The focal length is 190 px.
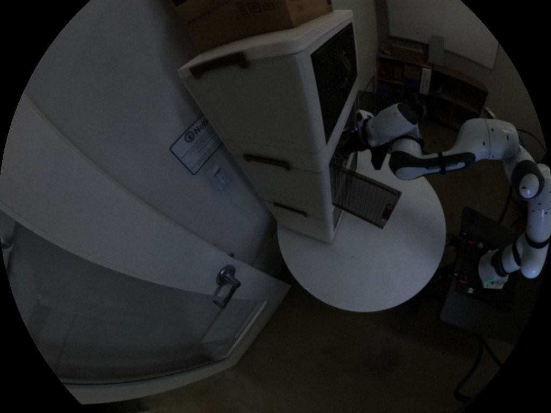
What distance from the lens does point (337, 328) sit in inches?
47.81

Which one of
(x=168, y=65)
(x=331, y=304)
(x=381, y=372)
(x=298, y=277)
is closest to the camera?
(x=168, y=65)

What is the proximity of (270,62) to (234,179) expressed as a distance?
52.5 cm

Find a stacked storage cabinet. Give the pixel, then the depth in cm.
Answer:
(273,90), 26.8 cm

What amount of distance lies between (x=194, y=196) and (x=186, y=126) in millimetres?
231

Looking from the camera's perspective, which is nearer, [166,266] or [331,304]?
[166,266]

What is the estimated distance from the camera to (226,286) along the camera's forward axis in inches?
27.29

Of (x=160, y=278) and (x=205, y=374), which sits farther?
(x=205, y=374)

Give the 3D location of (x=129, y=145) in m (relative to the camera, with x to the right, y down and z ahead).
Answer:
(-0.355, -0.149, 0.354)

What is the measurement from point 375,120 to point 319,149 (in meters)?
0.255

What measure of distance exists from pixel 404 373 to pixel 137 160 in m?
2.013

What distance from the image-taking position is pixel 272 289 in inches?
44.58

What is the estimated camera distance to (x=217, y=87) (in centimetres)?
31.0

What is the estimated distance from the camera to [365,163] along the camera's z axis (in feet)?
3.314

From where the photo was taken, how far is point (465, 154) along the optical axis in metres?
0.286

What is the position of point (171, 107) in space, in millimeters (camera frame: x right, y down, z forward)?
(-272, -258, 402)

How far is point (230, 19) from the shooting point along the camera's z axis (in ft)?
0.766

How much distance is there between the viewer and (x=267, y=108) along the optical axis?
31.2 cm
